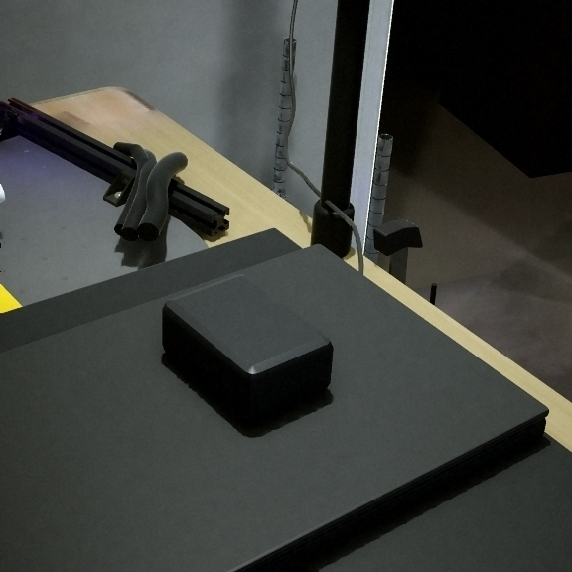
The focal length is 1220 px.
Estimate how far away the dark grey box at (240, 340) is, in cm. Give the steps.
Physical size ≈ 11.1 cm
Opposite edges: (187, 293), (308, 399)
Size in pixels = √((308 − 187)² + (399 − 293)²) = 161 px
Distance = focal length × physical size ÷ size in pixels = 1220 × 11.1 ÷ 161 = 84.1 cm
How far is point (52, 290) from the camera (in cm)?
108.1
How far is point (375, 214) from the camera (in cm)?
194.3
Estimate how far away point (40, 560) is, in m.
0.674
